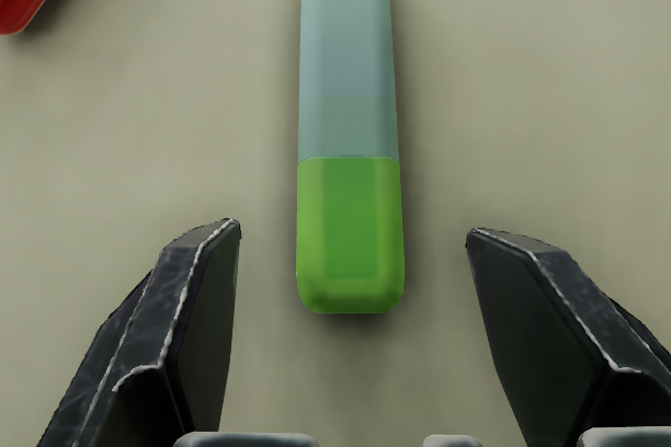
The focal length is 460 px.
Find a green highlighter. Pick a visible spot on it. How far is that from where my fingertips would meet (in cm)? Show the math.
Where the fingertips would meet: pixel (351, 243), depth ≈ 10.9 cm
Green highlighter: pixel (344, 30), depth ≈ 12.4 cm
Ahead = object depth − fingertip depth = 12.4 − 10.9 = 1.5 cm
Right of the fingertips ≈ -0.1 cm
Down from the fingertips ≈ -5.7 cm
Straight-line distance = √(ahead² + right² + down²) = √(1.5² + (-0.1)² + (-5.7)²) = 5.9 cm
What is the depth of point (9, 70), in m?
0.138
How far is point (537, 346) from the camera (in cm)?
7.2
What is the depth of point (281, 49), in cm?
14.0
